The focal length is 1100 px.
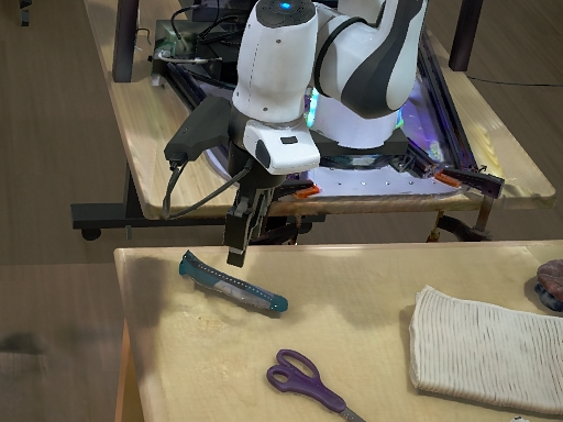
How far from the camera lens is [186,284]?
4.888 feet

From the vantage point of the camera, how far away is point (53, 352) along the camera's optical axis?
8.004ft

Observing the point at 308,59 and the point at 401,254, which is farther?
the point at 401,254

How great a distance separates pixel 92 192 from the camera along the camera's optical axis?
2.956 meters

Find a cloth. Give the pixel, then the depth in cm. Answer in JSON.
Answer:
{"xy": [519, 343], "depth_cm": 147.9}

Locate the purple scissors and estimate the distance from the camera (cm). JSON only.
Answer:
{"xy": [337, 406], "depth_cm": 133.2}

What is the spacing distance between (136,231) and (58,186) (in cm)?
27.6

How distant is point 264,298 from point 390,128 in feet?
1.405

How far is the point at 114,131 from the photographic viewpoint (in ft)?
10.580

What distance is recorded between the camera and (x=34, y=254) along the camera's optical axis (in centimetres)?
270.6

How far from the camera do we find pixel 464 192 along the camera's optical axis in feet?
5.791

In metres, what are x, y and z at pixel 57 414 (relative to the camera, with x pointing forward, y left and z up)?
(2.292, 0.466, -0.425)

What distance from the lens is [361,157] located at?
1.736 m

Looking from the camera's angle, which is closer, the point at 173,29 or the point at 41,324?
the point at 173,29

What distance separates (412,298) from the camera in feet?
5.065

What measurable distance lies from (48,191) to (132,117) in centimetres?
120.1

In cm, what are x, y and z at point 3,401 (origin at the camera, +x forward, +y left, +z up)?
(229.8, 58.0, -39.9)

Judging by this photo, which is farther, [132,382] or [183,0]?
[183,0]

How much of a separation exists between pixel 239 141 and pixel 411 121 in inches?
25.98
